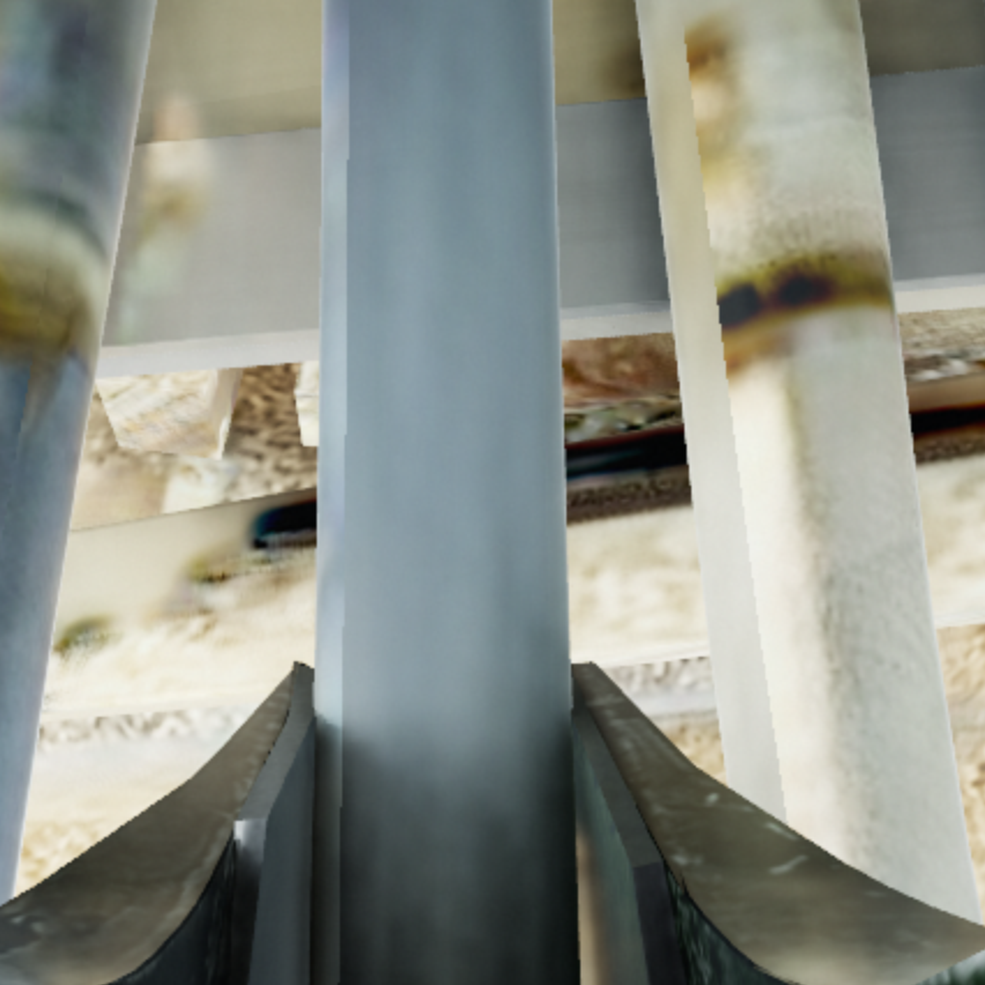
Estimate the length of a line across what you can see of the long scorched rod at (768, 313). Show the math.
Real size ≈ 3.4 cm
Endpoints: (673, 326), (894, 296)
Apparent size = √((894 - 673)² + (326 - 296)²) = 223 px
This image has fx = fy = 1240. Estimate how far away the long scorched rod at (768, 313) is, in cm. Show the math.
Depth = focal length × real size / apparent size = 1240 × 3.4 / 223 = 18.9 cm
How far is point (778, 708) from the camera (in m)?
0.183
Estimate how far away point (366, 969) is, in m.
0.114
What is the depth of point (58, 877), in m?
0.090
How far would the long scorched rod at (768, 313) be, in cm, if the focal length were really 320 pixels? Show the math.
Depth = focal length × real size / apparent size = 320 × 3.4 / 223 = 4.9 cm
